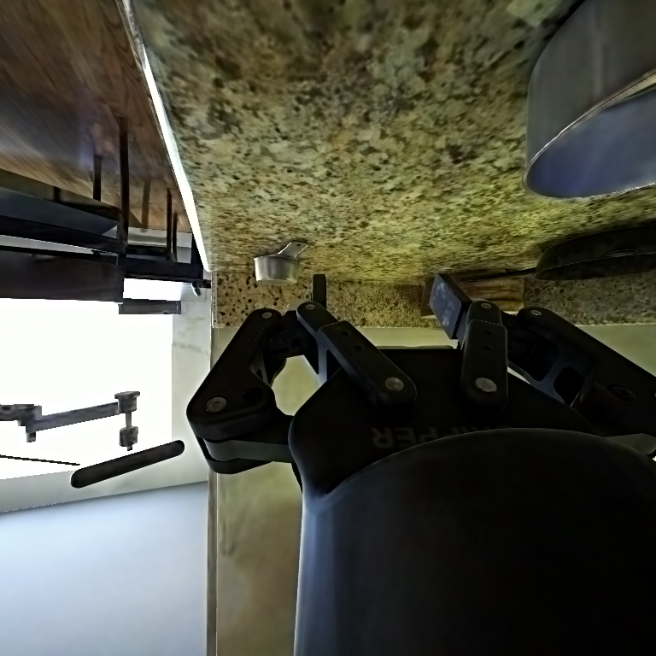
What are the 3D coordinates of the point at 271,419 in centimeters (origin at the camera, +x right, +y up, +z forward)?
(-1.6, -2.6, 7.9)

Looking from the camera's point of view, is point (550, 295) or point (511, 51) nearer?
point (511, 51)

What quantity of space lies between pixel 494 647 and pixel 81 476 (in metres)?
0.64

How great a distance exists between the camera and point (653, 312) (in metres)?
0.39

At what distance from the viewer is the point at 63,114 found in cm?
127.1

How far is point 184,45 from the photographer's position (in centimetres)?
11.5

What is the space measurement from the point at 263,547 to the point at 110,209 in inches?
59.62

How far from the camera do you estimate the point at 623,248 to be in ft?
0.99

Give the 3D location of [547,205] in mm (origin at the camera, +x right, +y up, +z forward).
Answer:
(208, 116, 259)

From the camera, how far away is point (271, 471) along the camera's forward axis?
54.6cm

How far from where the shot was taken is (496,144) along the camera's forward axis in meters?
0.18

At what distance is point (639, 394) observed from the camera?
78 mm

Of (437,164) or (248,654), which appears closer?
(437,164)

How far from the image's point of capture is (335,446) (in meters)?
0.07

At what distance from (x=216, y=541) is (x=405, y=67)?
2.318ft

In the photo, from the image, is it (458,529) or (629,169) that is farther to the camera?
(629,169)
